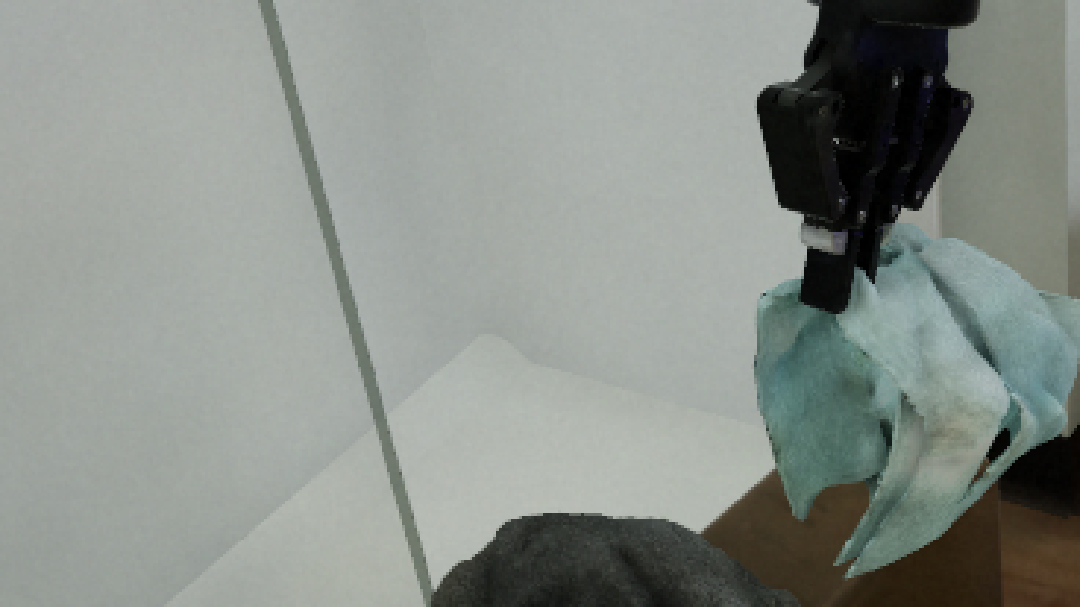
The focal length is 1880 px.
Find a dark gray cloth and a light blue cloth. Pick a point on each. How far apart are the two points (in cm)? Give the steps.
Dark gray cloth: at (582, 582), depth ≈ 89.9 cm
Light blue cloth: at (975, 341), depth ≈ 84.1 cm
Gap across the image ≈ 21.0 cm
Depth gap = 89.9 - 84.1 = 5.8 cm
Distance = sqrt(gap across the image^2 + depth gap^2) = sqrt(21.0^2 + 5.8^2) = 21.8 cm
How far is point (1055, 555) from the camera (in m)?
2.05
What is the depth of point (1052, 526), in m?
2.09
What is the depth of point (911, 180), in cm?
82.3
